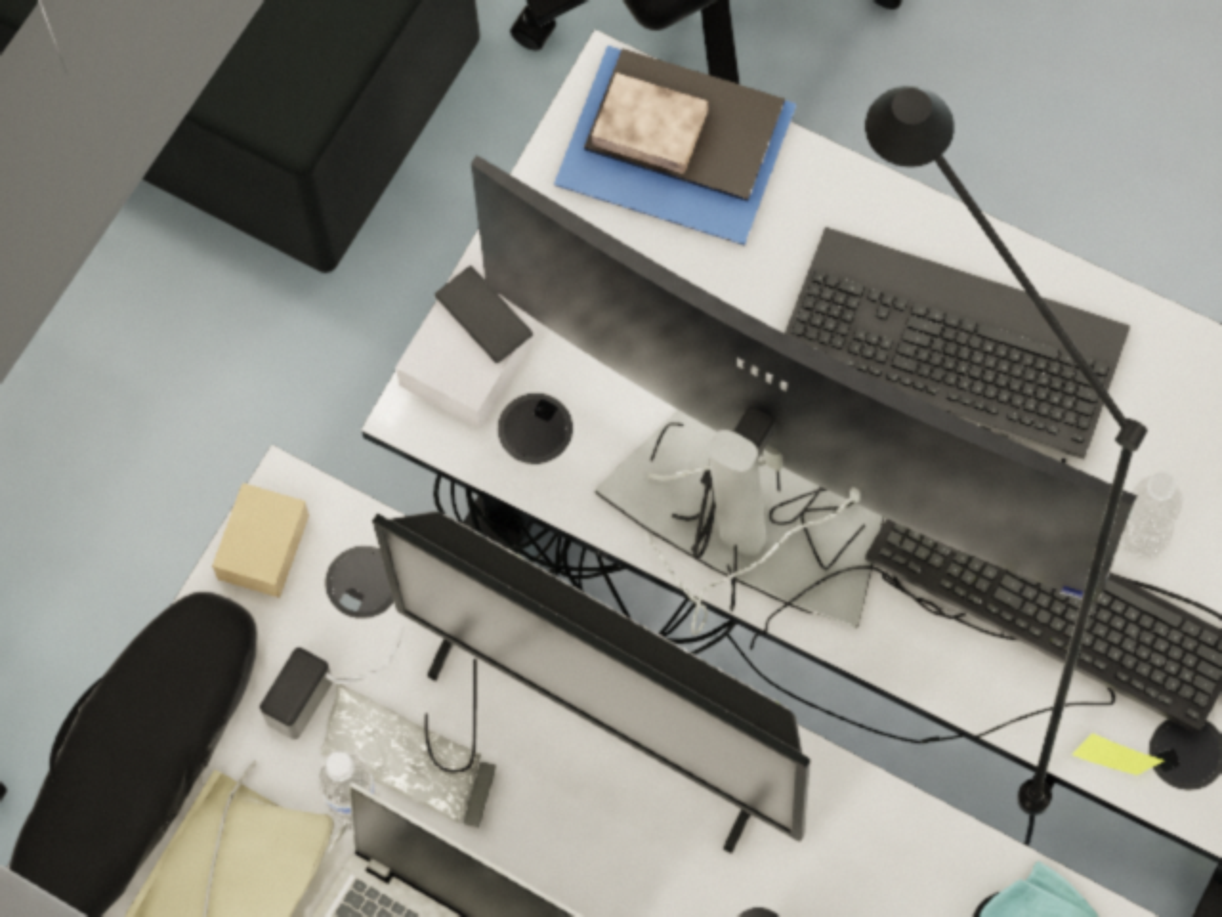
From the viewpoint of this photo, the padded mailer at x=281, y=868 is 4.36 m away.
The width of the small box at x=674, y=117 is 0.12 m.
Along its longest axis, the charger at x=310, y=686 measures 0.10 m.
